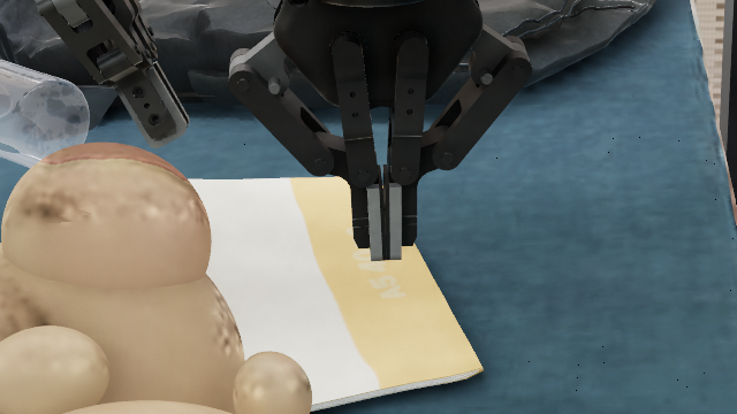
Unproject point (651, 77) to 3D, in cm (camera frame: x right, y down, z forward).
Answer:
(17.8, -8.2, 96.8)

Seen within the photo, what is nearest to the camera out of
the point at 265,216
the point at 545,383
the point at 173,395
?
the point at 173,395

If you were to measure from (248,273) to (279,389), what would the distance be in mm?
223

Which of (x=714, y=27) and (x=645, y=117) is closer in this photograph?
(x=645, y=117)

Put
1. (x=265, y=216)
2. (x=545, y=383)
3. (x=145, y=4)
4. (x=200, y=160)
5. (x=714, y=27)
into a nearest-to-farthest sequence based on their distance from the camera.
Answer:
(x=545, y=383)
(x=265, y=216)
(x=200, y=160)
(x=145, y=4)
(x=714, y=27)

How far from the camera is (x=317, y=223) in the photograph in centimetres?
81.3

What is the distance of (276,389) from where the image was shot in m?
0.548

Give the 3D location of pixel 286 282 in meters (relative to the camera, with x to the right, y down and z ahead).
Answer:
(-0.041, 0.037, 0.759)

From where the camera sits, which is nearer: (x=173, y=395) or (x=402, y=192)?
(x=173, y=395)

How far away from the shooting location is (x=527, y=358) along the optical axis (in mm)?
702

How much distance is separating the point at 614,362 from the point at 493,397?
60mm

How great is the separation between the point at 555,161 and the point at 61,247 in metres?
0.385

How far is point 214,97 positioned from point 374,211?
339 mm

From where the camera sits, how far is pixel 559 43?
96.7cm

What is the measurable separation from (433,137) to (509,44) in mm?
51

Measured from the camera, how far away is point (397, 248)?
2.170ft

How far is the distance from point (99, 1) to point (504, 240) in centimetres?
24.0

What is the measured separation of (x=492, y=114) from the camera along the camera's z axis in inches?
24.90

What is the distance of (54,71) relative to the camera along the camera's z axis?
964 mm

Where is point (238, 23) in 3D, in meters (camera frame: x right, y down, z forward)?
(-0.079, -0.113, 0.941)

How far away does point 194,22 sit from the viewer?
37.52 inches

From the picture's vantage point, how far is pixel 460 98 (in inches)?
25.48

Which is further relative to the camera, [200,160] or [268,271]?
[200,160]
